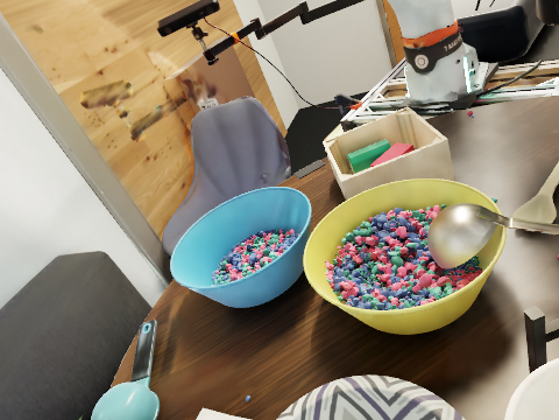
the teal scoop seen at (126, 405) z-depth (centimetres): 37.3
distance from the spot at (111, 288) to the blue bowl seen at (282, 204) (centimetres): 116.1
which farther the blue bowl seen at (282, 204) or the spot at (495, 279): blue bowl seen at (282, 204)
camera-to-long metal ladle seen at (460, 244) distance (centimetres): 32.1
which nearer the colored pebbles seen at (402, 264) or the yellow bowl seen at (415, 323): yellow bowl
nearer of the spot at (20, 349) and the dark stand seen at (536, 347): dark stand seen at (536, 347)
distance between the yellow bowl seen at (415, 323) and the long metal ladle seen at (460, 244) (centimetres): 7.2
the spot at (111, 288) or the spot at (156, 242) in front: spot at (111, 288)
